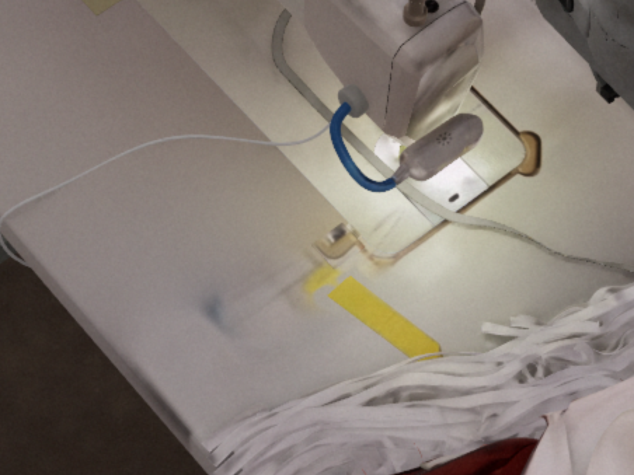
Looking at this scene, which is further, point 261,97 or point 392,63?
point 261,97

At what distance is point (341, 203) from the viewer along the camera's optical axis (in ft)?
5.435

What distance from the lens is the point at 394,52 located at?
1.463 meters

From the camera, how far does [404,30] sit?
146.3 cm

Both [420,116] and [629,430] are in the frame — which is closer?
[629,430]

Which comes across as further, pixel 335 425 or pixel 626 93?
pixel 335 425

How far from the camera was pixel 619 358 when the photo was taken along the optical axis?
157.0 cm

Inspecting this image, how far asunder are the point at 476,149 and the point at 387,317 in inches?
7.46

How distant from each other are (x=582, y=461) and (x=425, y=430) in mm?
182

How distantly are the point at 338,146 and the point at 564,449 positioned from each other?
0.320m

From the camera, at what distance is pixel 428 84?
4.890ft

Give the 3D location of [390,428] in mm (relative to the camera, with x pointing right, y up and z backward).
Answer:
(61, -158, -1539)

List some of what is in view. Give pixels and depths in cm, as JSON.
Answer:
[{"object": "yellow tape strip", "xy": [352, 296], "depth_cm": 161.3}, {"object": "machine lamp", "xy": [421, 166], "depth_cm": 151.8}, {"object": "grey strip", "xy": [438, 210], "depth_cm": 165.2}]

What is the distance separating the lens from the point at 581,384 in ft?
5.112

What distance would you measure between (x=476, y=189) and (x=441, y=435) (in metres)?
0.246

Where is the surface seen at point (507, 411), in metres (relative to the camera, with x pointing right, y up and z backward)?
(0.158, -0.144, -1.545)

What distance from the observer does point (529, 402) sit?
60.98 inches

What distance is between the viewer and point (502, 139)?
1693 mm
